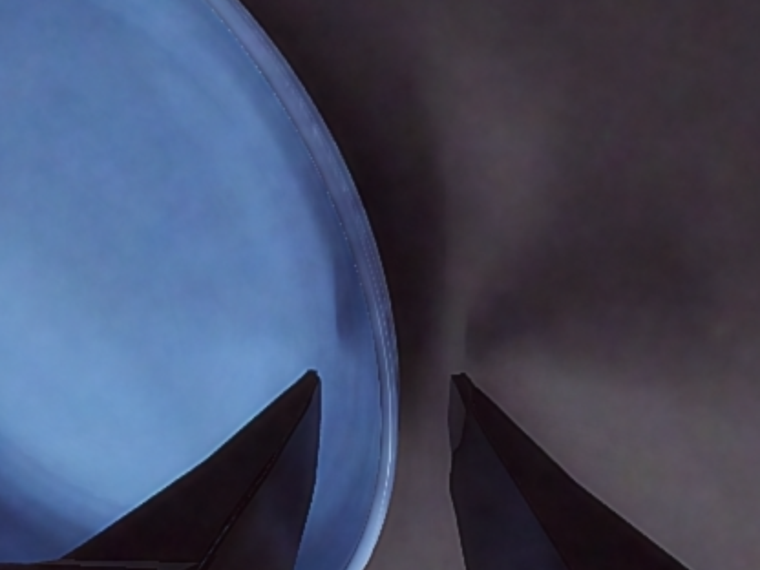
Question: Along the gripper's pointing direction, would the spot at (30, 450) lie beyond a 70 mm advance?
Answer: Nope

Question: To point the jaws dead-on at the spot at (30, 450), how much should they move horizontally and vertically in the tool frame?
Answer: Move the gripper 109 mm left and 57 mm down.

